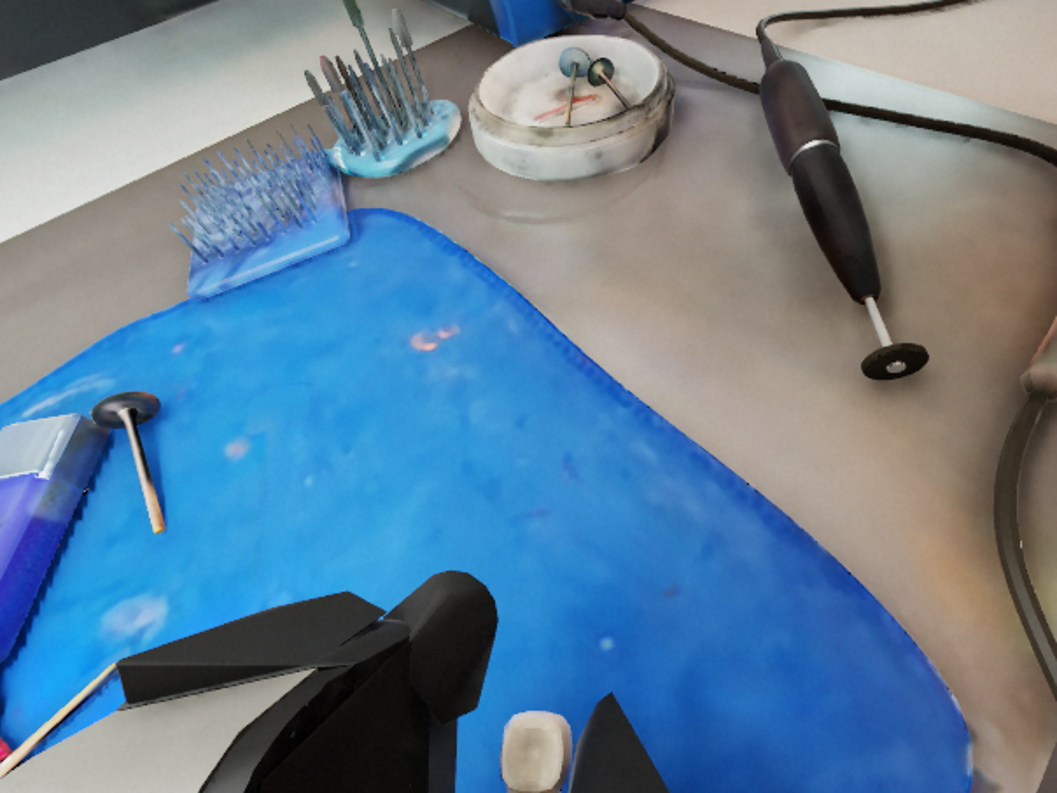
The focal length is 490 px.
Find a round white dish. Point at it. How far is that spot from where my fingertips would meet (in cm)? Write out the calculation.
Where the fingertips would meet: at (535, 758), depth ≈ 7.0 cm
Round white dish: at (501, 109), depth ≈ 23.2 cm
Ahead = object depth - fingertip depth = 23.2 - 7.0 = 16.2 cm
Right of the fingertips ≈ -3.4 cm
Down from the fingertips ≈ -16.8 cm
Distance = sqrt(ahead^2 + right^2 + down^2) = sqrt(16.2^2 + (-3.4)^2 + (-16.8)^2) = 23.6 cm
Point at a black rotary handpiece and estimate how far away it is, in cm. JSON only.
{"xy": [804, 156], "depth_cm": 17.7}
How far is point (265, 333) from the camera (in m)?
0.167
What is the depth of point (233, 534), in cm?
12.7
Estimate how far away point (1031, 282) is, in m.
0.156
